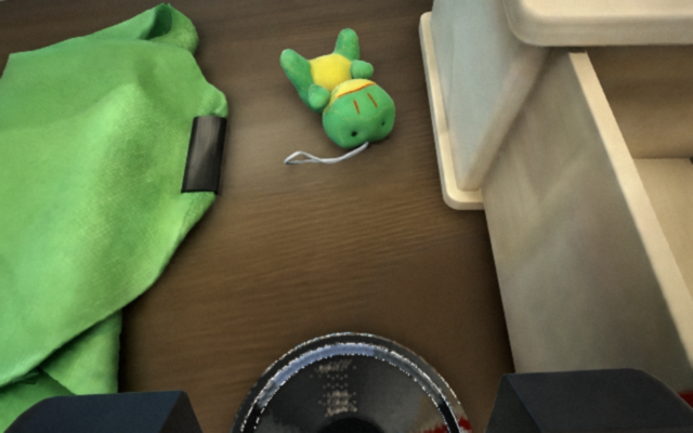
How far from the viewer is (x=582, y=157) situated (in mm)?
110

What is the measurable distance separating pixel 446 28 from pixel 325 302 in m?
0.161

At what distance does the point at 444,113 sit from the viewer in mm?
220

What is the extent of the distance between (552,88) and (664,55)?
0.056 m

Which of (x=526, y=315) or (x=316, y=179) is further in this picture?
(x=316, y=179)

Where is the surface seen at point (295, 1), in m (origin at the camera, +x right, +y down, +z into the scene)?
(-0.038, -0.159, 0.287)

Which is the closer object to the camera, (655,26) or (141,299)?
(655,26)

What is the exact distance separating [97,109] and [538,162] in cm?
21.1

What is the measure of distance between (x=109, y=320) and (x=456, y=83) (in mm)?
194

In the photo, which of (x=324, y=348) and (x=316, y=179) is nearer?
(x=324, y=348)

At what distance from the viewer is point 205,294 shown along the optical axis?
18.2 cm

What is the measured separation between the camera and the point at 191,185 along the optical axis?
202 mm

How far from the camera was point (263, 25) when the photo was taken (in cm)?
27.4

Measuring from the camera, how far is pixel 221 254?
19.1 centimetres

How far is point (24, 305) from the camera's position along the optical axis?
0.522ft

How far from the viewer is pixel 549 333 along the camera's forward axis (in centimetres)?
12.8

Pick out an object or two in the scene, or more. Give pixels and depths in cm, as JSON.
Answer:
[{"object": "green doll", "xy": [325, 81], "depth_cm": 21.3}]

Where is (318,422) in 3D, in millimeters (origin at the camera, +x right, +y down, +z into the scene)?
(-11, 82, 154)
